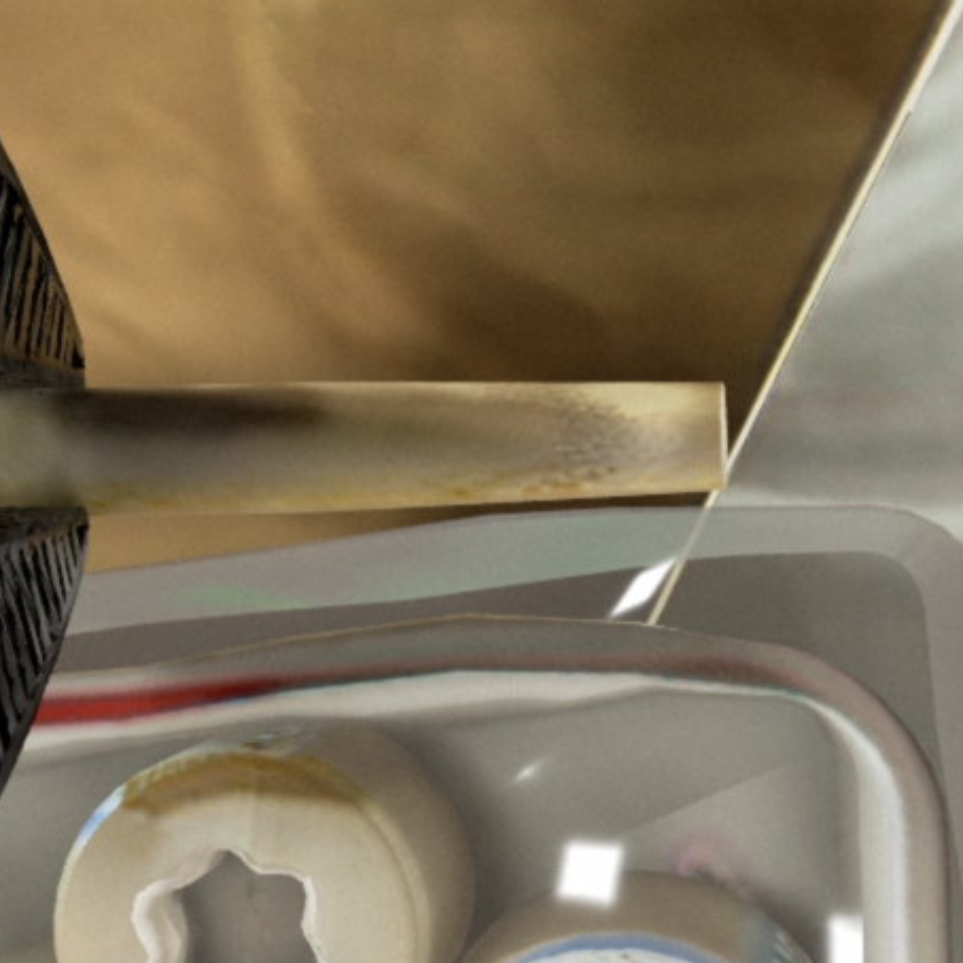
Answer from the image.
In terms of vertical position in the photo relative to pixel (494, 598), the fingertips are further up.
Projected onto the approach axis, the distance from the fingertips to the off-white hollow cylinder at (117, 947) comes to 0.046 meters.
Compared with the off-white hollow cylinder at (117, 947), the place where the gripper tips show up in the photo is higher.
